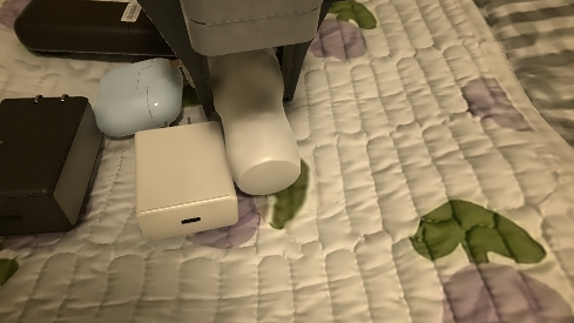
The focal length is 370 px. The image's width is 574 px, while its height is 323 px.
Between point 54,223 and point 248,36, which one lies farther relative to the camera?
point 54,223

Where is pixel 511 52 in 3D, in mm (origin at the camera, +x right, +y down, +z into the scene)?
(139, -68, 231)

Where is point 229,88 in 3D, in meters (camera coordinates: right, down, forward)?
(-0.030, -0.037, 0.190)

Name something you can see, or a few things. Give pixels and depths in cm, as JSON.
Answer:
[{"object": "light blue earbud case", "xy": [123, 103], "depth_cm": 20.1}, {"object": "long black case", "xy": [59, 29], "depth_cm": 22.7}, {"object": "white charger", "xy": [186, 179], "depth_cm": 17.0}, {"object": "black charger", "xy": [45, 184], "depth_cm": 15.3}]

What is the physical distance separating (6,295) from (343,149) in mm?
167

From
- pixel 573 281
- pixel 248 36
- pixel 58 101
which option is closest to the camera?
pixel 248 36

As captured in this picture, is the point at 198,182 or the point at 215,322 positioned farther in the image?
the point at 198,182

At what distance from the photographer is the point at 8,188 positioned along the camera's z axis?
150mm

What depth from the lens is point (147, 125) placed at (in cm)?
20.5

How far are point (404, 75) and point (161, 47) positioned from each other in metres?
0.157

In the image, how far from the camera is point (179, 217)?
16.5cm

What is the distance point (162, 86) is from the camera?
0.206 meters

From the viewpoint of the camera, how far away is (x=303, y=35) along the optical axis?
117mm

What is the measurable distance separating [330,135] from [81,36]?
0.546 feet

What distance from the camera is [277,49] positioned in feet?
0.712

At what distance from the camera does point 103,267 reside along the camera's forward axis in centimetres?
15.9

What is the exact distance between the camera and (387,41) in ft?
0.845

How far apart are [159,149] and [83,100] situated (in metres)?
0.052
